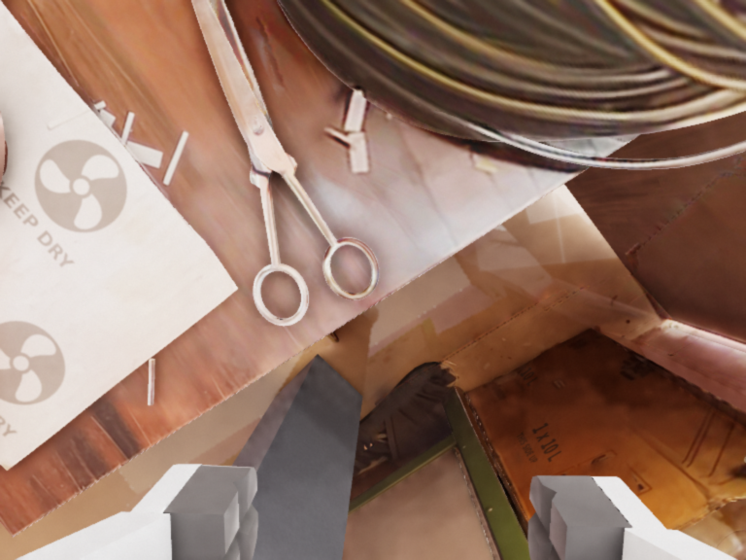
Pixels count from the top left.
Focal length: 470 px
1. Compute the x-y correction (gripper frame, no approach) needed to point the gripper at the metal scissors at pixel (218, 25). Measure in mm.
77 to the left and 140 up
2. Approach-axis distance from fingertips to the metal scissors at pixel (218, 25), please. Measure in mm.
133
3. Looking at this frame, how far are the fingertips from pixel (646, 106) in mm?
179
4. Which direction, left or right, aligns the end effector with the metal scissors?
left
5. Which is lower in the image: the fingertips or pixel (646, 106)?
the fingertips
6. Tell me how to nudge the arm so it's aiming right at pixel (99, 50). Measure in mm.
134 to the left and 132 up
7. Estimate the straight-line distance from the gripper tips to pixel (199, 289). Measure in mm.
166
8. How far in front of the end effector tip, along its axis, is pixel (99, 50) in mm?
137
